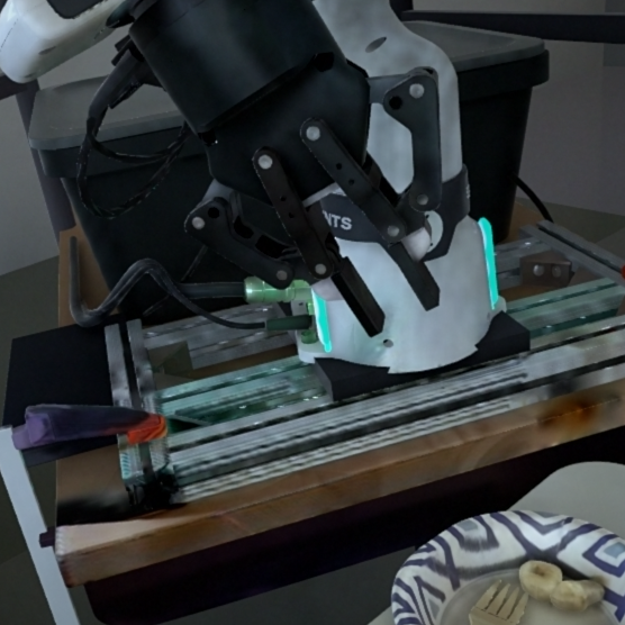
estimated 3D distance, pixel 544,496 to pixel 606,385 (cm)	14.2
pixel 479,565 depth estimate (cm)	49.9
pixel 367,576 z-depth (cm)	151.7
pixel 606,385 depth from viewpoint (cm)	66.5
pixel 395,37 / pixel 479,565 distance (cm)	36.4
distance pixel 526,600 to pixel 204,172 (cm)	52.1
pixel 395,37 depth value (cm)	57.4
